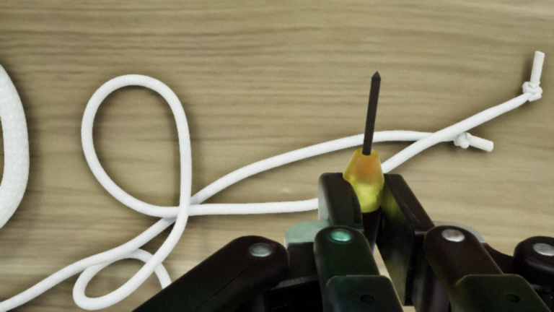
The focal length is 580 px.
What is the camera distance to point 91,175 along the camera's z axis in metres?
0.346

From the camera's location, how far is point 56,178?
345 mm

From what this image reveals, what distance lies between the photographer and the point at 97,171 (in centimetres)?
33.8

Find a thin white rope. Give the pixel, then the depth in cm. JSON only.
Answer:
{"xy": [118, 295], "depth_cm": 31.0}

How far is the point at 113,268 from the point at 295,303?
0.848ft

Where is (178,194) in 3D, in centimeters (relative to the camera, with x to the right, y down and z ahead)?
(-6.0, 2.3, 35.1)

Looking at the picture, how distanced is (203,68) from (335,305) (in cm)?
25.8

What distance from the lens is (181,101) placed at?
0.342m

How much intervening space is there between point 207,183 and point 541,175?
8.16 inches

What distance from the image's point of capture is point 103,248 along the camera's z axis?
1.159 ft

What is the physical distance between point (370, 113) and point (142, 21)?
0.217 m

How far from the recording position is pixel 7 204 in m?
0.330

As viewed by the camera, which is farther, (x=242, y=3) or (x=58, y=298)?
(x=58, y=298)

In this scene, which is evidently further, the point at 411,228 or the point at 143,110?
the point at 143,110

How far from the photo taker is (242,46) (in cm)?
33.9

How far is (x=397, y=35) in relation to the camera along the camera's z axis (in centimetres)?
34.2

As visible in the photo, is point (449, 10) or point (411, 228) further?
point (449, 10)

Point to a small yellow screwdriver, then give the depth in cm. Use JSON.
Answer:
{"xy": [368, 183], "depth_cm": 16.1}

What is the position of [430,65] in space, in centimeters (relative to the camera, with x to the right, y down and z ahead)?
(9.2, -5.4, 34.6)
